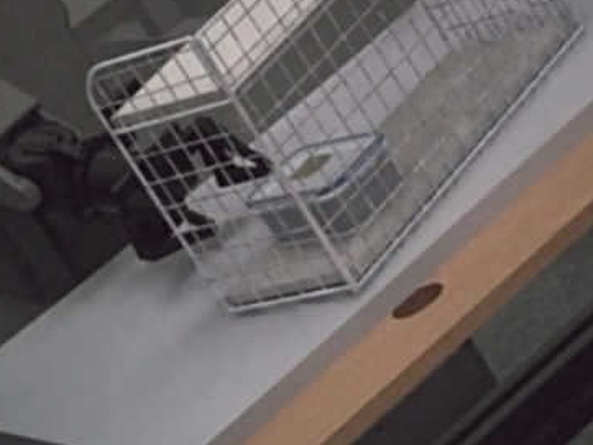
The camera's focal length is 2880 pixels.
[request] closest to cam between the spot at (176, 194) and the spot at (68, 261)?
[A] the spot at (68, 261) [B] the spot at (176, 194)
[reply] B
[request] I'd like the distance from the camera to the spot at (406, 357).
[A] 7.3 ft [B] 12.9 ft [C] 40.2 ft [D] 22.8 ft
[reply] A
[request] Of the two, the spot at (547, 409) and the spot at (173, 207), which is closest to the camera?
[A] the spot at (547, 409) [B] the spot at (173, 207)
[reply] A
[request] Quick one: depth of the spot at (217, 79)?
[A] 7.4 ft [B] 11.4 ft [C] 4.8 ft
[reply] A
[request] Please give distance of the spot at (173, 207) from the spot at (406, 357).
[A] 1.4 ft [B] 0.6 ft [C] 2.1 ft [D] 0.9 ft
[reply] D
[request] Is the camera more than 4 ft away from the spot at (482, 120)?
[A] Yes [B] No
[reply] A
[request] How far do you reckon the spot at (68, 261) is from the spot at (176, 194)?
[A] 0.8 ft [B] 0.4 ft [C] 1.6 ft
[reply] C
